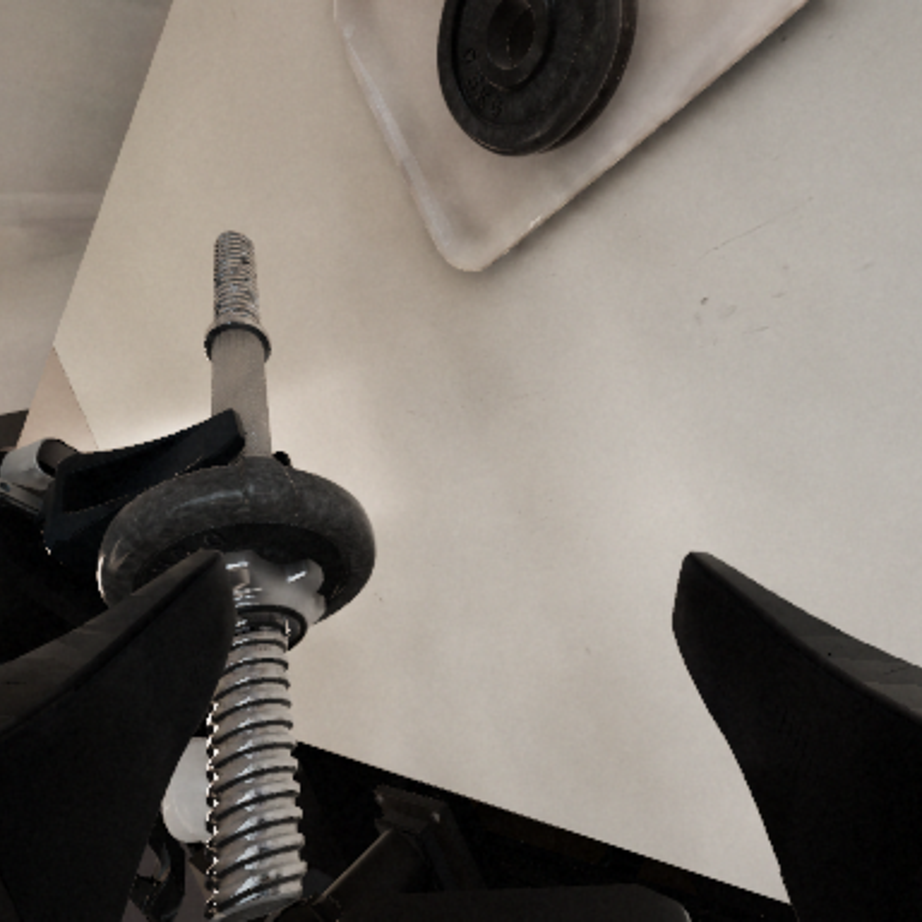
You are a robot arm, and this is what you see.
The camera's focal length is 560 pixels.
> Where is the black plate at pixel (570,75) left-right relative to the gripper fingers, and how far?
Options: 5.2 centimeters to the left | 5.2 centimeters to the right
5.2 centimeters to the right
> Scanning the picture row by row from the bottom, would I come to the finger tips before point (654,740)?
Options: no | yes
no
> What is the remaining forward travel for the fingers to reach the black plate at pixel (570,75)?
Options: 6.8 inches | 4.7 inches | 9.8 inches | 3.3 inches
6.8 inches
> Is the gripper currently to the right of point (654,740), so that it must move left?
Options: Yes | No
No
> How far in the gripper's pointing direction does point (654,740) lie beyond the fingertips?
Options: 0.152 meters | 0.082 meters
0.152 meters
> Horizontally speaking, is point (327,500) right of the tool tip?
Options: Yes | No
No
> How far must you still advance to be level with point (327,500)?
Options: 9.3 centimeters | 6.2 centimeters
6.2 centimeters
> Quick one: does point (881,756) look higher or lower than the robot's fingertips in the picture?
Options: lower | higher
lower
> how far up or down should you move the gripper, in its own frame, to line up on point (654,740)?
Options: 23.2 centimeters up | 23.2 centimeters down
23.2 centimeters down
